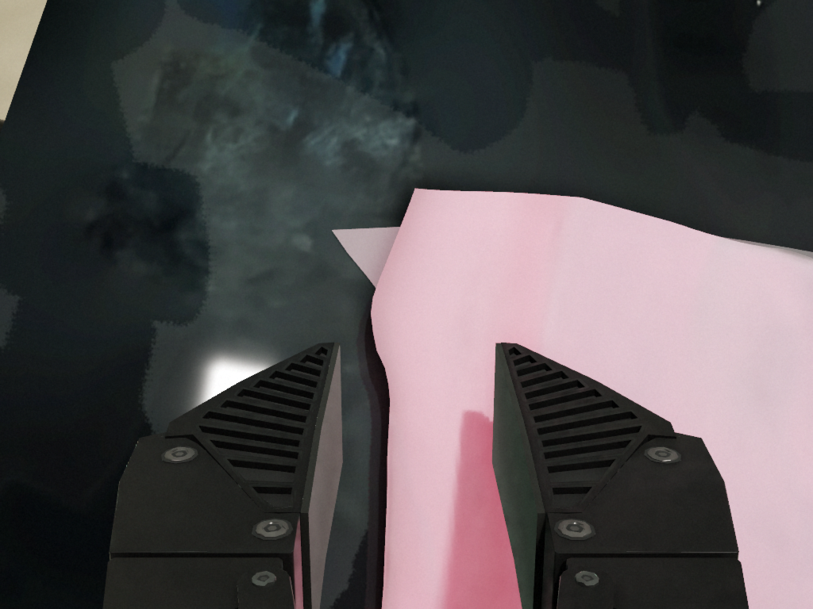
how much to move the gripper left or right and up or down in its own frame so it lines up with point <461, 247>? 12 millimeters to the right and 18 millimeters up.
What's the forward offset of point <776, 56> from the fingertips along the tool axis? 122 millimeters.
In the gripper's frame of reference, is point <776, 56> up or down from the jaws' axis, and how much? 62 millimeters up.
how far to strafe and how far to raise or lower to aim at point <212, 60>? 55 millimeters to the left and 63 millimeters up.
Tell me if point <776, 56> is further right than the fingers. Yes.
